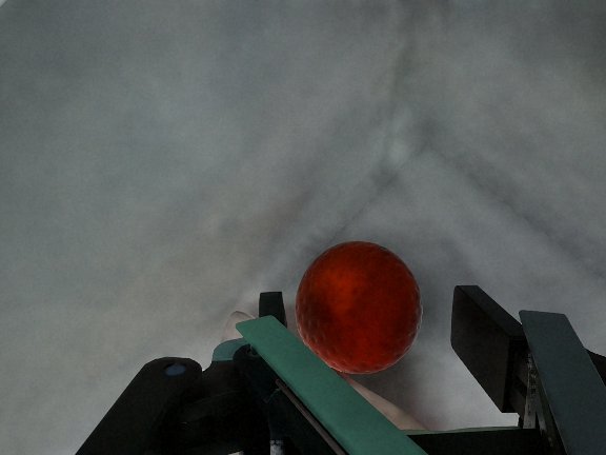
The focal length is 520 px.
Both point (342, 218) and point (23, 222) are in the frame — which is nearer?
point (23, 222)

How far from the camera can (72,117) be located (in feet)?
0.33

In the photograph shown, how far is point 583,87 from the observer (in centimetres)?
13.6

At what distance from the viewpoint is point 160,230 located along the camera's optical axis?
143mm

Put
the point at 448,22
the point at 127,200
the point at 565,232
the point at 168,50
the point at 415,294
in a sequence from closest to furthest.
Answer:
the point at 168,50
the point at 127,200
the point at 448,22
the point at 415,294
the point at 565,232

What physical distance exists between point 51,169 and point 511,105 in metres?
0.13

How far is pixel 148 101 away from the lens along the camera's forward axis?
11.1cm

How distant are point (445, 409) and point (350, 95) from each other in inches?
4.75

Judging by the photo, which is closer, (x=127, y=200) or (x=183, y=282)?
(x=127, y=200)

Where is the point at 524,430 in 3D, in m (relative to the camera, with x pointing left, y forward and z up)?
(-0.040, 0.098, -0.037)

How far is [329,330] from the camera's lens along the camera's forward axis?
16.5 cm

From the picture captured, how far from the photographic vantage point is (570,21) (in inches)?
4.74

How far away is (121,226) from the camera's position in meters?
0.13

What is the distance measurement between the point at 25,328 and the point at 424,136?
0.539ft

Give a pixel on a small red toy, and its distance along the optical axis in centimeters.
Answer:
[360,279], 16.5 centimeters

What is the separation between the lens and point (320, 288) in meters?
0.17

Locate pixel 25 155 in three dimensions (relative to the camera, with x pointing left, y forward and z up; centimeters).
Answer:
(5.5, 9.9, 1.4)

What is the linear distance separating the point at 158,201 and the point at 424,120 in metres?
0.12
